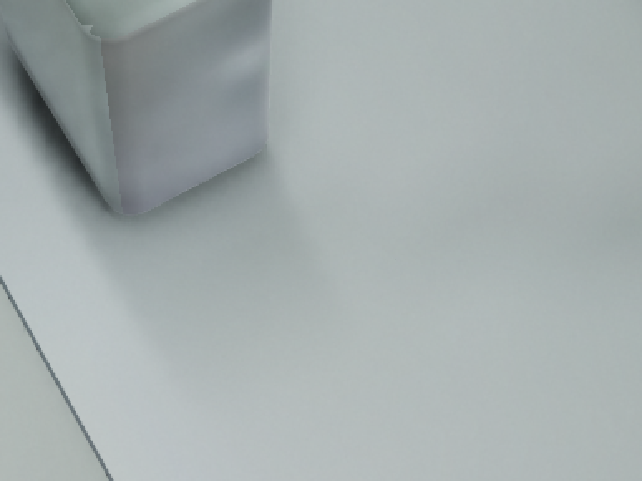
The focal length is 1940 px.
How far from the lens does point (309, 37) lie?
0.907 ft

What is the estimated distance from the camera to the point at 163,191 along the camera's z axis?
258 mm

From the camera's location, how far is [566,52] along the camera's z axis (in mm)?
277

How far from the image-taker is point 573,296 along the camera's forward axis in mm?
262

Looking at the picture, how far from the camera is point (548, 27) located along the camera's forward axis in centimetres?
27.8

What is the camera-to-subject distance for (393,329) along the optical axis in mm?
259

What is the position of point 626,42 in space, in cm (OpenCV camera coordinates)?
(4.3, -2.8, 27.8)

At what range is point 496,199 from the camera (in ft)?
0.88

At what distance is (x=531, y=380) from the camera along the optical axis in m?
0.26

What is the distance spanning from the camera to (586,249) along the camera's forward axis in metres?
0.26
